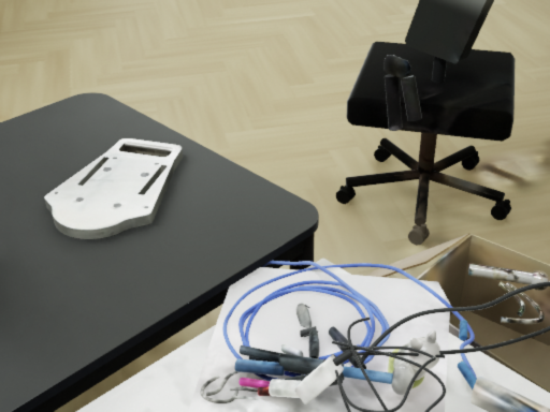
Find the depth of the spot at pixel 294,359.
[A] 54.9 centimeters
[B] 250.5 centimeters
[C] 151.1 centimeters
[D] 91.1 centimeters
[D]
What's the 3D distance the spot at pixel 181,309 to the spot at pixel 294,359?
[A] 9.3 centimeters
[B] 19.6 centimeters
[C] 13.5 centimeters
[D] 6.4 centimeters
[B]
Which is farther from the spot the photo was taken from, the spot at pixel 429,366 or the spot at pixel 230,162?
[A] the spot at pixel 429,366
[B] the spot at pixel 230,162
[B]
Distance of the spot at pixel 244,171 from the lens?
[A] 131.5 centimeters
[B] 215.3 centimeters
[A]
what's the real distance the spot at pixel 230,162 to the spot at pixel 244,171
[A] 4.0 centimeters
[B] 6.1 centimeters
[A]
